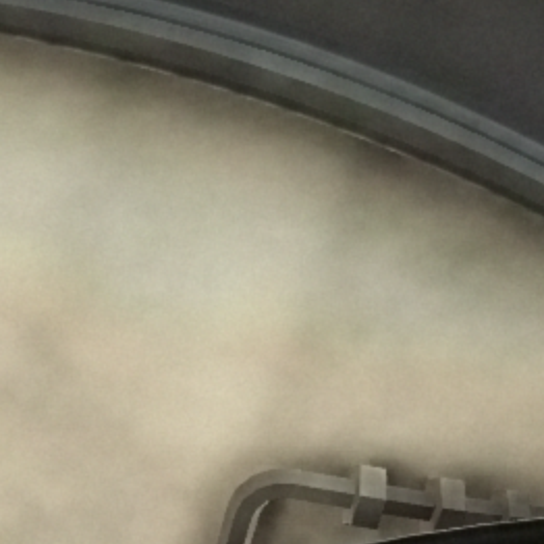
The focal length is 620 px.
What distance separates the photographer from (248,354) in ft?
0.28

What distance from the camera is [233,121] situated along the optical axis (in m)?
0.08

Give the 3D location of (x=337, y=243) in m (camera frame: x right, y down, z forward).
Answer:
(0.009, -0.004, 0.082)

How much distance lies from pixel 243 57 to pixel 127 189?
34mm

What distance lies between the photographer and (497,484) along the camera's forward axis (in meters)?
0.09

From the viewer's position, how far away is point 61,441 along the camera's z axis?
0.09 meters

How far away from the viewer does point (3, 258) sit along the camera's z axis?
0.08 meters

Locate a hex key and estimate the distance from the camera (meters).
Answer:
(360,507), 0.080 meters

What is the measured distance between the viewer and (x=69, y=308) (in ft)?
0.28

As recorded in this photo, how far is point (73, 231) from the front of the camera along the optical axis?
82 millimetres

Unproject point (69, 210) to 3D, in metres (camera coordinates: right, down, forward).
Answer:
(-0.027, -0.009, 0.081)

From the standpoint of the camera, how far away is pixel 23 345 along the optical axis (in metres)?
0.09

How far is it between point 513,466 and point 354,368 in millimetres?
31

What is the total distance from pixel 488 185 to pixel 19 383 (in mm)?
69
